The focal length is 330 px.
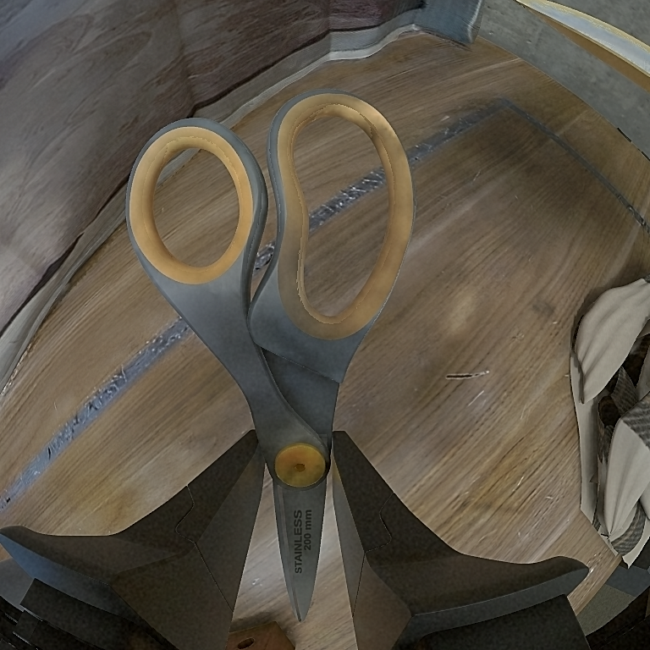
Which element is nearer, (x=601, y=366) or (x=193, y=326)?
(x=193, y=326)

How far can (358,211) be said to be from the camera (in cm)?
30.2

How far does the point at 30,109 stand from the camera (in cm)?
13.4

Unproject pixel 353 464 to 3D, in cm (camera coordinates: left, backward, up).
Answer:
(-0.7, -7.9, -3.5)

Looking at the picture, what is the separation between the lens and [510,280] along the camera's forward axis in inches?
10.76

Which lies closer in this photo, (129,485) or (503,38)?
(129,485)

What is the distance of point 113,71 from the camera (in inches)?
6.44

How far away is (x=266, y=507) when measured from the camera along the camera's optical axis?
0.733 ft

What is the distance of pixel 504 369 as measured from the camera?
0.815 feet

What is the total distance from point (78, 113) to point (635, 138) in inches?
31.65

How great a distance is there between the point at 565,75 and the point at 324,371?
73.2 centimetres

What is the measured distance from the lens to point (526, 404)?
238 mm

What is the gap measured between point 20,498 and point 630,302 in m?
0.655

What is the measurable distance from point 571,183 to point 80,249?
57.3cm

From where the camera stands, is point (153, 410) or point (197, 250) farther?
point (197, 250)

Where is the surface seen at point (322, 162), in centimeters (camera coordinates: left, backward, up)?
(0.2, -32.5, 17.3)

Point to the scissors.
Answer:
(294,429)

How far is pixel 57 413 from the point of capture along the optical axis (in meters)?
0.250
